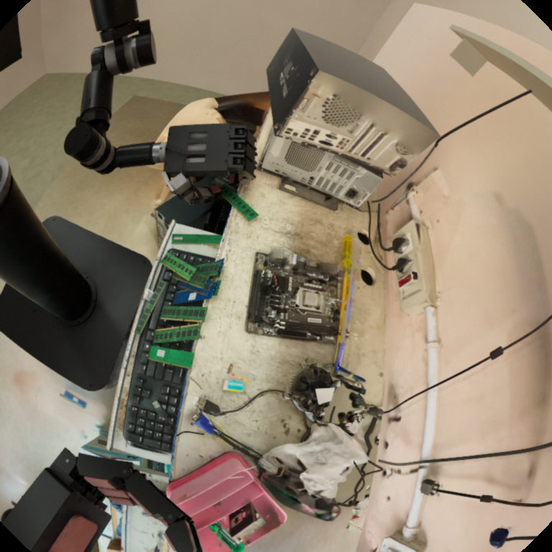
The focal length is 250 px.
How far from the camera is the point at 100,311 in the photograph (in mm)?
728

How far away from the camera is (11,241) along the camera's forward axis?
0.280 metres

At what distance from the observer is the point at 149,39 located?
0.354 m

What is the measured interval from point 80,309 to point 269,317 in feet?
2.109

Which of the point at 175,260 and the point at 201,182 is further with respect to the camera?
the point at 201,182

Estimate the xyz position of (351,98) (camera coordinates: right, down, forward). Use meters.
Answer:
(0.148, -0.347, 0.397)

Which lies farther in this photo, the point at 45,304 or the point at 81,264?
the point at 81,264

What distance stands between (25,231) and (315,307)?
625mm

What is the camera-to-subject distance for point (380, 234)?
2.249 feet

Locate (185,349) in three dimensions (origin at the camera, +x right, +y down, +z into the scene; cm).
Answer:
(-18.8, 15.3, 49.2)

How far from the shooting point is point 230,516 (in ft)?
0.739

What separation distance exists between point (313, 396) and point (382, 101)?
584mm

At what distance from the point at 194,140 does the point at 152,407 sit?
1.788 feet

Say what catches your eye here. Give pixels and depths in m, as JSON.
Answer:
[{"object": "green ram module", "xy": [227, 195], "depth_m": 0.580}, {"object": "pc case", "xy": [333, 116], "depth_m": 0.440}, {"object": "black cpu fan heatsink", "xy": [309, 385], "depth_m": 0.425}, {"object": "motherboard", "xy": [306, 287], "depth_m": 0.548}, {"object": "crumpled plastic bag", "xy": [318, 462], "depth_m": 0.369}]

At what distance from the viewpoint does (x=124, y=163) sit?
1.427 feet

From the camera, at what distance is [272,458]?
35.8cm

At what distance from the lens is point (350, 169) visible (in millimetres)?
584

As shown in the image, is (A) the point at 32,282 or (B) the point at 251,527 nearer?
(B) the point at 251,527
